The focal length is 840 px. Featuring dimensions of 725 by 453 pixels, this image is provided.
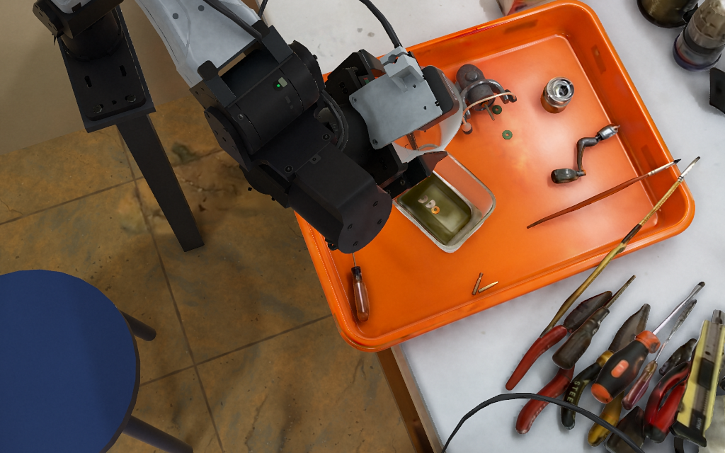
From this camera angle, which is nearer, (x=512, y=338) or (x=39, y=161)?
(x=512, y=338)

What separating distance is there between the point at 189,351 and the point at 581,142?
0.937 meters

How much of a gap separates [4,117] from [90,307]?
62.0 cm

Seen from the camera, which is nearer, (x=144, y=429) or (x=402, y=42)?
(x=402, y=42)

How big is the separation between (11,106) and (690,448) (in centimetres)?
131.2

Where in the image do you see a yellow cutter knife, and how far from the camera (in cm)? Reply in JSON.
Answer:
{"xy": [689, 427], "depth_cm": 82.4}

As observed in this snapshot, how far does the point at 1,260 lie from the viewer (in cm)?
164.5

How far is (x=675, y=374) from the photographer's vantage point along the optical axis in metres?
0.850

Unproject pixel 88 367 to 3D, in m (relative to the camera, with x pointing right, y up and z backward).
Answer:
(-0.373, -0.192, -1.140)

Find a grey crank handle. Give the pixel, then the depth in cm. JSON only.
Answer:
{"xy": [568, 173], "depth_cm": 92.6}

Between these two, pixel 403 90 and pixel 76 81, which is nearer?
pixel 403 90

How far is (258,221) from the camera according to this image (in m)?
1.693

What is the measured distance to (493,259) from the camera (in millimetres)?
907

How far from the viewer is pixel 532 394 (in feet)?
2.482

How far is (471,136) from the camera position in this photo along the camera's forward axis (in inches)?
37.55

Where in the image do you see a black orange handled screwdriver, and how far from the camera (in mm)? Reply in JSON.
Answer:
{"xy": [619, 365], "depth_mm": 837}

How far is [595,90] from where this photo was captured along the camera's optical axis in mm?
979

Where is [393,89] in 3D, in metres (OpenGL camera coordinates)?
(0.025, 0.112, -0.683)

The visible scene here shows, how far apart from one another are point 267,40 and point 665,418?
1.793ft

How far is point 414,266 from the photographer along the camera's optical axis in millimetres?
900
